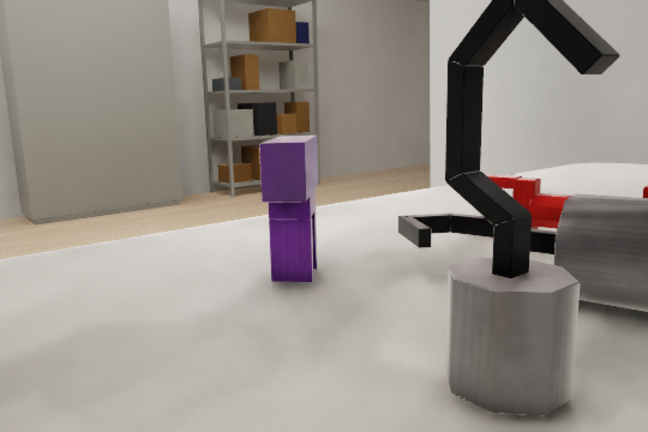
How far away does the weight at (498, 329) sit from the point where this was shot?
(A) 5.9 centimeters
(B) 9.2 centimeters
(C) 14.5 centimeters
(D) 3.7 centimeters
(B)
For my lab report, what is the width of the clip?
1.5 centimeters.
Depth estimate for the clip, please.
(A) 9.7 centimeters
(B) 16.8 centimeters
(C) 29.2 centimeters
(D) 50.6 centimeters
(B)
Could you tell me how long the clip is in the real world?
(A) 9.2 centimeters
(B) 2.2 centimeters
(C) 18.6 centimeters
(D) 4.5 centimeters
(D)
